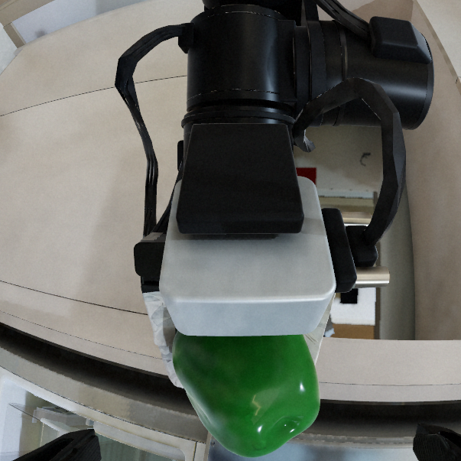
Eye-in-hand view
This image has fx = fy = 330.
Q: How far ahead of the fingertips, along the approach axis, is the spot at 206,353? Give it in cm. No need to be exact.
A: 6 cm.
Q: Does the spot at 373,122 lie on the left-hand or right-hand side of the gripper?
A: Right.
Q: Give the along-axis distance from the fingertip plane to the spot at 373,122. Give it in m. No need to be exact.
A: 0.06 m.
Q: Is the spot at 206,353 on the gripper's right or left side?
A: Left.
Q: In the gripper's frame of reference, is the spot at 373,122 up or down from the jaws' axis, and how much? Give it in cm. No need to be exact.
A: Up by 13 cm.
